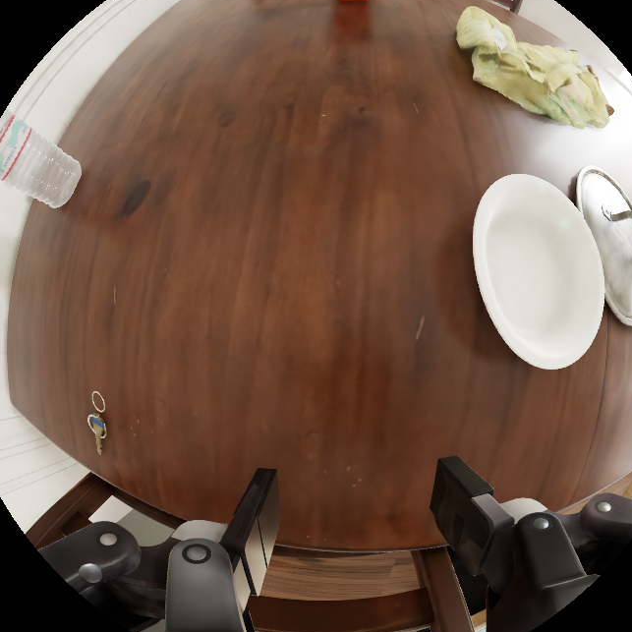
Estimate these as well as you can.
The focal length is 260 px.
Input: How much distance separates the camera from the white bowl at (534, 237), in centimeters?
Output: Around 14.9 cm.
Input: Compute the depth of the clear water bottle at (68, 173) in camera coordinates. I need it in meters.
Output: Around 0.168 m.
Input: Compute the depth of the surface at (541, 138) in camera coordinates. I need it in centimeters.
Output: Around 15.6 cm.
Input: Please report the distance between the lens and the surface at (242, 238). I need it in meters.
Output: Around 0.169 m.
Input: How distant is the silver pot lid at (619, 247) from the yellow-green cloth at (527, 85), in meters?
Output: Around 0.206 m.
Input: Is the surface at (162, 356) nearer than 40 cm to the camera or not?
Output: Yep.
